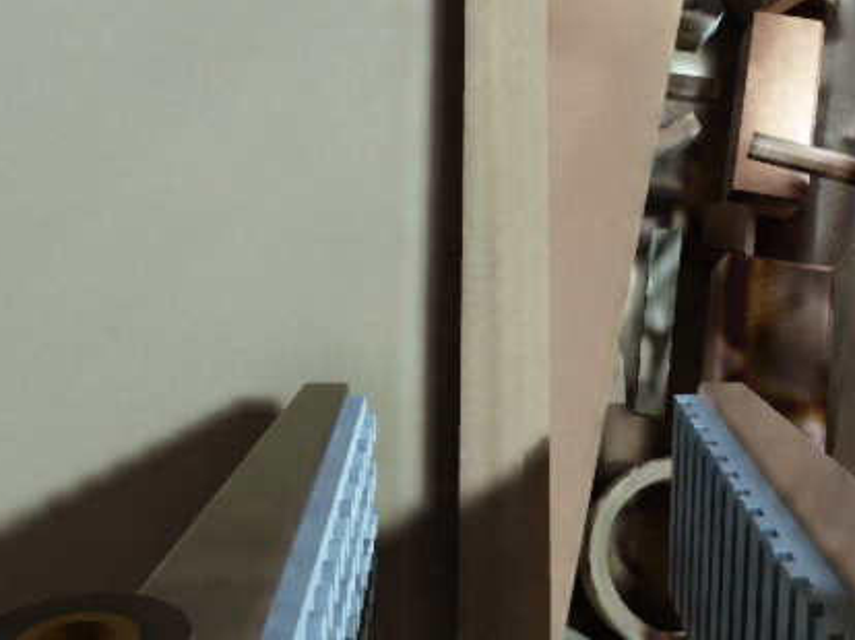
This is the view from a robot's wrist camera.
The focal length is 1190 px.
Measured against the claw, the spot at pixel (x=835, y=362) lies right.
The spot at pixel (x=5, y=42) has a depth from the camera of 15.4 cm.
The sideways and vertical offset from the gripper's axis to the spot at pixel (x=5, y=42) is 6.6 cm left and 4.8 cm up.
The spot at pixel (x=835, y=362) sits 32.8 cm from the camera.
